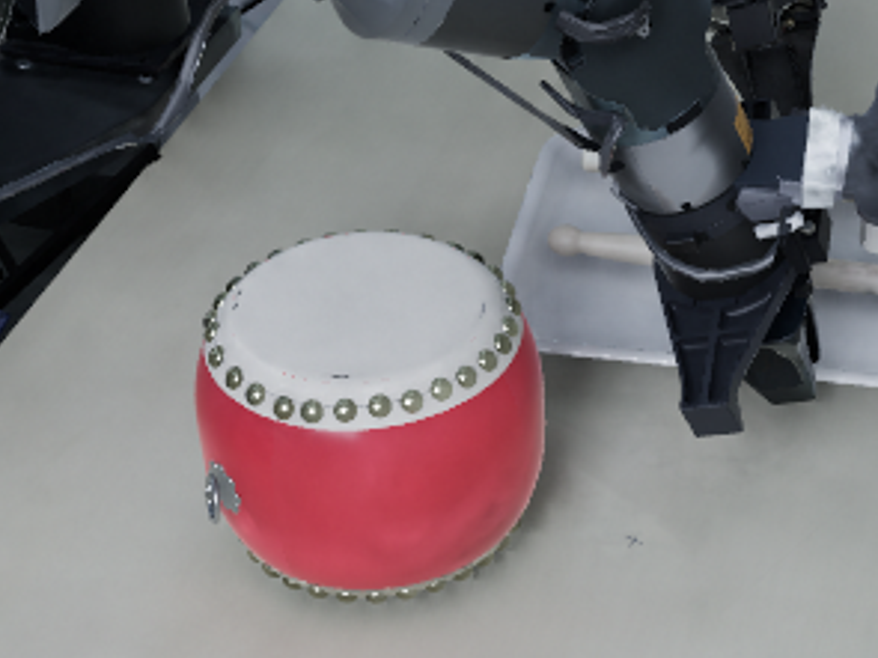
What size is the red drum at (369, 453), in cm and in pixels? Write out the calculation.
True size ≈ 14.7 cm
Endpoints: (369, 232), (369, 601)
Size in pixels = 601 - 232 = 369 px
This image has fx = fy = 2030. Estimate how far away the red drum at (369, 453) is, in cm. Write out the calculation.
Depth = focal length × true size / size in pixels = 2030 × 14.7 / 369 = 80.9 cm
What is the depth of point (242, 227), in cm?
102.4
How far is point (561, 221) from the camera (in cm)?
99.7
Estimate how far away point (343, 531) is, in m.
0.761
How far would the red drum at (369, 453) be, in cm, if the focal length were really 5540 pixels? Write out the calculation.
Depth = focal length × true size / size in pixels = 5540 × 14.7 / 369 = 220.7 cm
